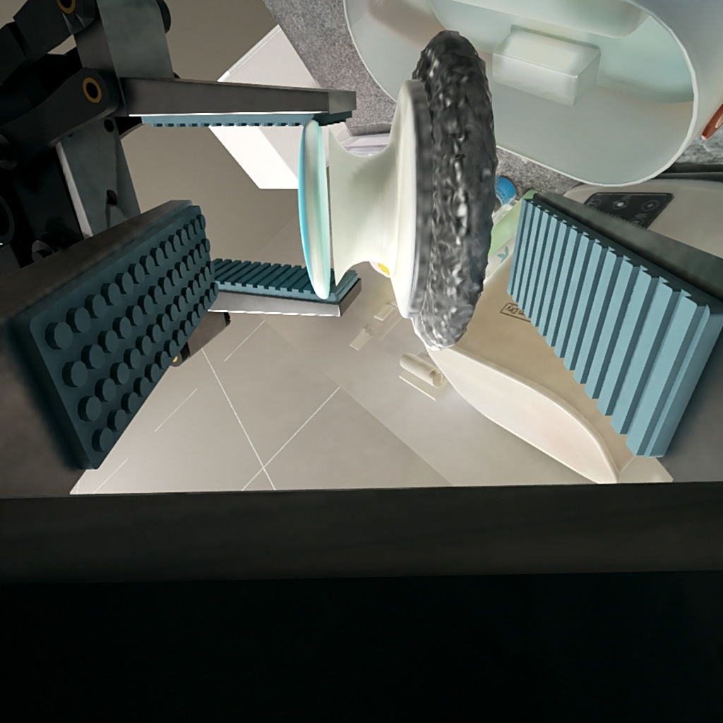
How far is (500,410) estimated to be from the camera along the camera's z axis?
50.3 centimetres

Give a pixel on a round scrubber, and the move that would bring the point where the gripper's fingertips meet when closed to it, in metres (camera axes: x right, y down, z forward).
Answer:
(426,181), offset (0.015, -0.013, -0.004)

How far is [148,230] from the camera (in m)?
0.077

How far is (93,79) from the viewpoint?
0.122m

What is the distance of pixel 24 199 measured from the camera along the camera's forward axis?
0.517ft

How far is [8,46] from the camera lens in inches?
4.90

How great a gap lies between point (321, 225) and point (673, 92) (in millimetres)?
225

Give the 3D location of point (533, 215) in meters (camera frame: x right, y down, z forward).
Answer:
(0.036, -0.031, 0.092)

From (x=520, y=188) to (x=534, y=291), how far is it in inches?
26.09

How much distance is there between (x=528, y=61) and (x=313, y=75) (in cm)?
74.4

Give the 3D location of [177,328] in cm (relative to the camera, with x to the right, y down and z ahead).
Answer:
(-3.5, -0.6, 8.4)

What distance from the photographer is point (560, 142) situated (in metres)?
0.240

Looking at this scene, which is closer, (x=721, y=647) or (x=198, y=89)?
(x=721, y=647)

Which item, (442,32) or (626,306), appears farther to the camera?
(442,32)

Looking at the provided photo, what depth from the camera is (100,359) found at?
0.188ft

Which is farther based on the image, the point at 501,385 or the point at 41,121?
the point at 501,385

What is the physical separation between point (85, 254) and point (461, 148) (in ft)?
0.247

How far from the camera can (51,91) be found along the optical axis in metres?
0.152
